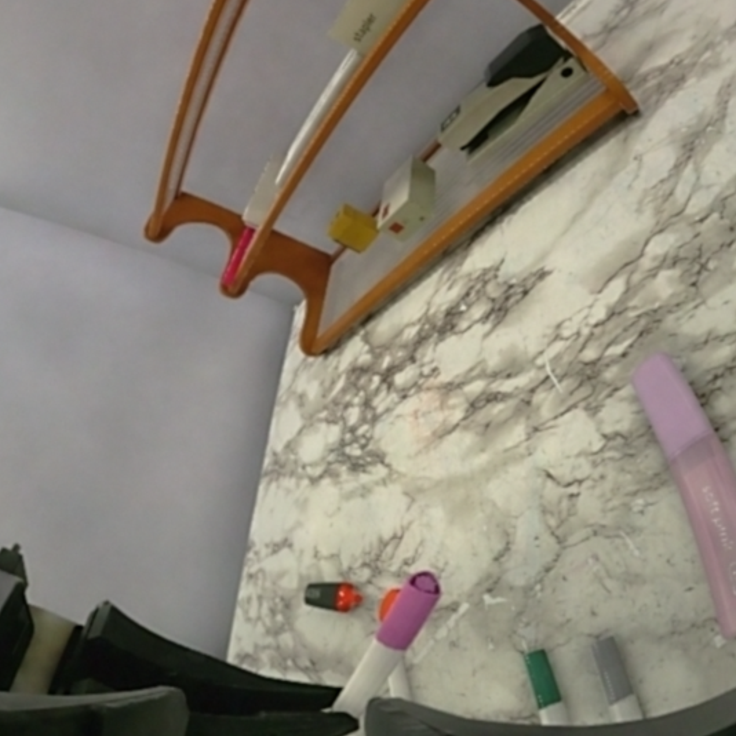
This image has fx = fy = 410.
Q1. Need to know if the light purple cylinder at (676, 423) is further from the camera than the spot at pixel (561, 250).
A1. no

Q2. Need to know if the spot at pixel (356, 160) is further from the camera than the magenta cylinder at (389, 634).
A2. yes

Q3. Need to know if the spot at pixel (79, 375) is further from the camera than the spot at pixel (590, 244).
A3. yes

